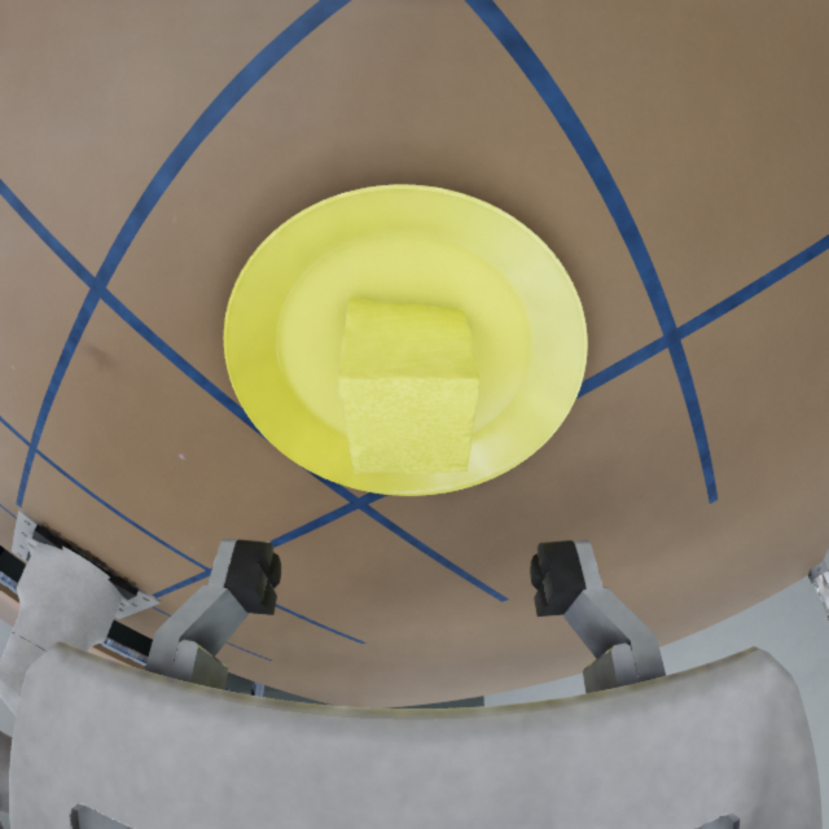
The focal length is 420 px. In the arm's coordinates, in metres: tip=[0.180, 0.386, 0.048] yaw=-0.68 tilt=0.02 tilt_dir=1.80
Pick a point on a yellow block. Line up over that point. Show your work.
Yellow block: at (429, 394)
Where the gripper would land: (410, 413)
Gap right in the image: about 0.007 m
Gap up in the image: about 0.009 m
Image right, in the arm's axes = (cos(yaw), sin(yaw)) = (cos(-0.68), sin(-0.68)) = (0.778, -0.629)
Image up, in the arm's axes = (-sin(yaw), cos(yaw)) = (0.629, 0.778)
Move = gap right * image right + gap up * image up = 0.007 * (0.778, -0.629) + 0.009 * (0.629, 0.778) = (0.011, 0.003) m
New position = tip + move = (0.180, 0.386) + (0.011, 0.003) = (0.191, 0.389) m
Length of the move = sqrt(0.011^2 + 0.003^2) = 0.011 m
Lined up already (within 0.02 m)? 0.011 < 0.02, so yes
